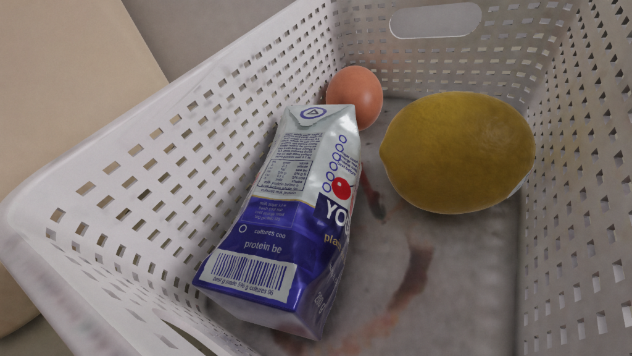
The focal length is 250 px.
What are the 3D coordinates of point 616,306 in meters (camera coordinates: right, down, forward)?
(0.064, 0.027, 0.053)

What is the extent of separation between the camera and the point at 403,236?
12.7cm

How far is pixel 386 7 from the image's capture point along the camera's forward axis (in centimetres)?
16.9

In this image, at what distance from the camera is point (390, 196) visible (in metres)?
0.145

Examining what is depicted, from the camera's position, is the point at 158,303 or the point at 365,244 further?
the point at 365,244

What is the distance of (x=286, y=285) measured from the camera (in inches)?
3.03

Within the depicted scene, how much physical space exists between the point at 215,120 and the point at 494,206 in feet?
0.473

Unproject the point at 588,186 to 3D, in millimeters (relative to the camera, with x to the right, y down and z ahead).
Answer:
(81, 3, 74)

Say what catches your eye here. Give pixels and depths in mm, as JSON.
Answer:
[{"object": "yellow lemon", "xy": [434, 174], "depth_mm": 98}]

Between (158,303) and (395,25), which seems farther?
(395,25)

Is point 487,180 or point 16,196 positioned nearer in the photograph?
point 16,196

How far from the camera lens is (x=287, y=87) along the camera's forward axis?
0.512ft

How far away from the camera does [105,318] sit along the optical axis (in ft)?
0.123

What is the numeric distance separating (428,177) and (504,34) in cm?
24.0

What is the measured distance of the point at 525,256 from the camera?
103 mm

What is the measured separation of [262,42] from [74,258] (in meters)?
0.120

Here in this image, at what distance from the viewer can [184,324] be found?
0.071 m

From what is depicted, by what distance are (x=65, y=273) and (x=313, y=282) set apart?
0.060 m
